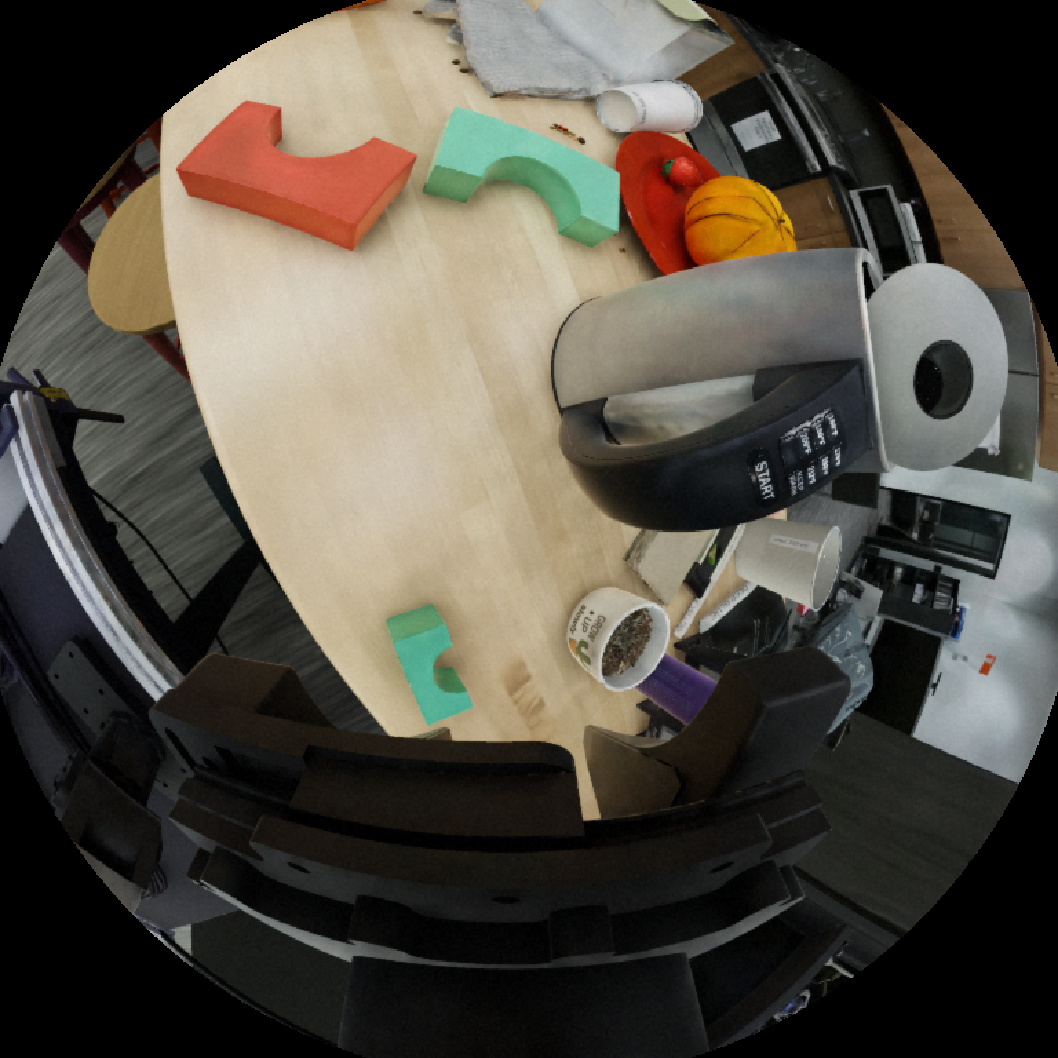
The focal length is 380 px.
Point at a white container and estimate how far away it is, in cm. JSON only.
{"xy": [630, 626], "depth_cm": 31.5}
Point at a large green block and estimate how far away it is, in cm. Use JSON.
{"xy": [473, 157], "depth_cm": 17.0}
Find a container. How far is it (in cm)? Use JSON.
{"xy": [794, 558], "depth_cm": 35.3}
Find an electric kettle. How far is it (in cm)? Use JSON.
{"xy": [671, 362], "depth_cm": 17.9}
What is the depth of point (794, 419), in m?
0.106
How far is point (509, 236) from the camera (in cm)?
23.2
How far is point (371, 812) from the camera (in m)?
0.027
